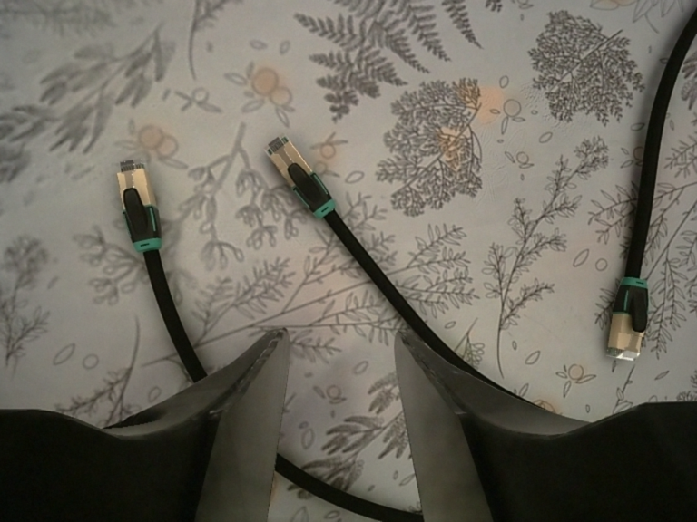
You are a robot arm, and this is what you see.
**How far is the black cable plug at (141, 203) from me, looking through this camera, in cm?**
17.3 centimeters

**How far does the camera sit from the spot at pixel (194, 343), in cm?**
18.6 centimeters

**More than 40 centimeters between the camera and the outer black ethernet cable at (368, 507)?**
No

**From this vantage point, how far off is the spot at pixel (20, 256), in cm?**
17.9 centimeters

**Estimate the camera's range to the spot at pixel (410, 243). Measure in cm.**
19.9 centimeters

